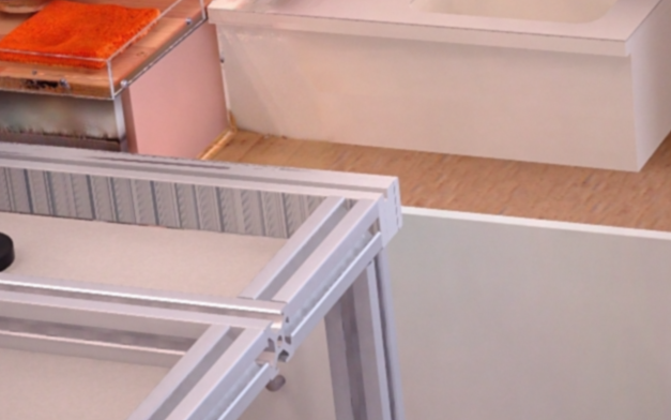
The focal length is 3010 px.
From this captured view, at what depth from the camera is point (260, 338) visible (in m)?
2.005

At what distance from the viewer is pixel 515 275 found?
2.399 meters

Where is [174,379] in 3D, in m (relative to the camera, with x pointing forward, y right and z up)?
(1.959, -0.105, -0.111)

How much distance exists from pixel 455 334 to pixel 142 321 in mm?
461

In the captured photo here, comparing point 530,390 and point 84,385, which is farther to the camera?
point 530,390

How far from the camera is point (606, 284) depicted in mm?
2368

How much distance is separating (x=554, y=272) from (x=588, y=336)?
6.0 cm

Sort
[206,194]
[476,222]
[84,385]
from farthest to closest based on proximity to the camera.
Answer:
1. [476,222]
2. [206,194]
3. [84,385]

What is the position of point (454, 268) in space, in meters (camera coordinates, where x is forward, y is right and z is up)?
(2.419, 0.096, -0.047)

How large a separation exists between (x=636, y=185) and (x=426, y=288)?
189mm

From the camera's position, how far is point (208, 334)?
2.011m

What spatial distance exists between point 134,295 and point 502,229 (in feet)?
1.357

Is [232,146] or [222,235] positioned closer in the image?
[222,235]

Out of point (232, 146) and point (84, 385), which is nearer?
point (84, 385)

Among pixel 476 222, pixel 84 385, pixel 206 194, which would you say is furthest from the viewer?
pixel 476 222

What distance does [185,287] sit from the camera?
7.107 ft

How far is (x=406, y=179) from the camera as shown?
2.473m

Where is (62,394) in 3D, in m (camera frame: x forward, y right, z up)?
(2.040, -0.185, -0.125)

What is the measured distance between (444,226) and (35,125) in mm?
352

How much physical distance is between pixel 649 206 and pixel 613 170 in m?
0.074

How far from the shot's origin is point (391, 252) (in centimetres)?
243.7

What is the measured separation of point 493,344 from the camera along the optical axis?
2436 millimetres

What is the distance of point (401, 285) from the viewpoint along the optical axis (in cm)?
244.8
